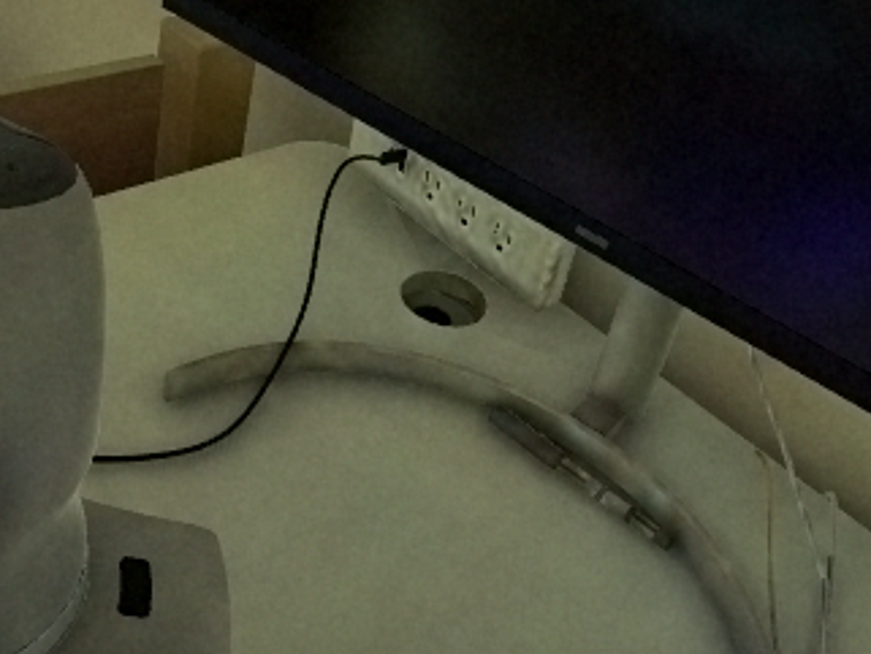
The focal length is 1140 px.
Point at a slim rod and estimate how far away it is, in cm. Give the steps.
Pixel: (560, 459)
Edges: (491, 409), (671, 548)
Size in pixels = √((671 − 491)² + (548 − 409)²) = 227 px
Actual size ≈ 13.9 cm
Distance from the camera = focal length × actual size ÷ size in pixels = 1140 × 13.9 ÷ 227 = 69.8 cm
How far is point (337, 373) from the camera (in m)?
0.736
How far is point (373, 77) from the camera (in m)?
0.615
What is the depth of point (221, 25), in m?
0.662
